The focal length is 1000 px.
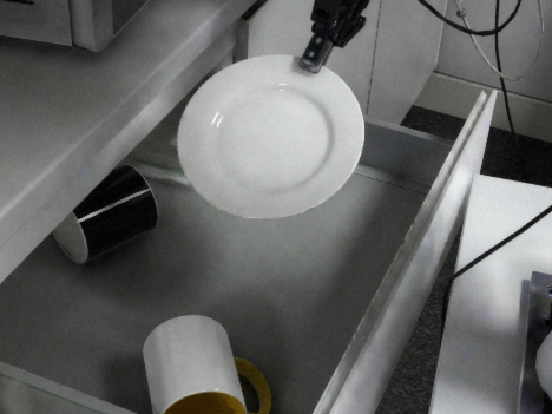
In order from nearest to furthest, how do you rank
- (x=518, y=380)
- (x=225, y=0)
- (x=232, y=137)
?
1. (x=518, y=380)
2. (x=232, y=137)
3. (x=225, y=0)

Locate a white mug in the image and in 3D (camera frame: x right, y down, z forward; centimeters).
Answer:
[210, 386], at (-5.7, 15.6, 87.6)

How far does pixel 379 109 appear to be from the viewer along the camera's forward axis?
2.113 metres

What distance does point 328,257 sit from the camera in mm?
1138

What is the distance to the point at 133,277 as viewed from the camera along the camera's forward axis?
3.601 feet

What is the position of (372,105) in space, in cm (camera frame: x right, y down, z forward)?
(19.6, -20.7, 204.3)

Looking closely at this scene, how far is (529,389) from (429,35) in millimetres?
1592

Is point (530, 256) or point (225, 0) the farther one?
point (225, 0)

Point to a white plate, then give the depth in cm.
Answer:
(248, 149), 101.3 cm

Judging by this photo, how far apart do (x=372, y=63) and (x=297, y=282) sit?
935 mm

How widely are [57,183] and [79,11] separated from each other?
0.197 meters

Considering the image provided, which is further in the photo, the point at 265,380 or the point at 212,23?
the point at 212,23

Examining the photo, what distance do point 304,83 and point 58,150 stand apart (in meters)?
0.259

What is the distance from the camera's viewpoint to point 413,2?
212.4 cm

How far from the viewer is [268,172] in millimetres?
999

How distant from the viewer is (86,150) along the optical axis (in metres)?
0.971

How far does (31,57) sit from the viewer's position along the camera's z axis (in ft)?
3.499

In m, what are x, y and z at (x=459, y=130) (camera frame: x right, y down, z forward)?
(0.481, -0.201, 2.613)

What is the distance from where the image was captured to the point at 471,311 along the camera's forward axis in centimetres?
101.4
